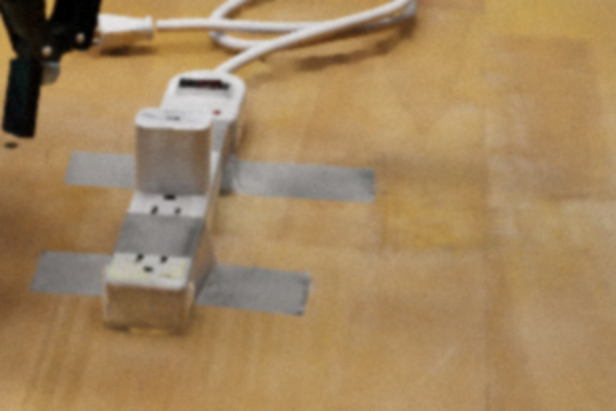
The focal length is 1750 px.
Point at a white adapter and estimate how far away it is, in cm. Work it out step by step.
Location: (186, 166)
Edge pixels: (173, 109), (173, 195)
Apparent span = 195 − 109 = 86 px
Physical span ≈ 4.8 cm
Distance = focal length × physical span / apparent span = 1750 × 4.8 / 86 = 97.7 cm
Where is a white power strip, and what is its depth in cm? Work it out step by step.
Location: (128, 278)
Edge pixels: (103, 288), (193, 294)
Apparent span = √((193 − 103)² + (294 − 288)²) = 90 px
Physical span ≈ 4.6 cm
Distance = focal length × physical span / apparent span = 1750 × 4.6 / 90 = 89.4 cm
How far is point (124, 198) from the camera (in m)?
1.042
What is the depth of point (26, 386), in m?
0.857
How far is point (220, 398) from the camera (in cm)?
84.8
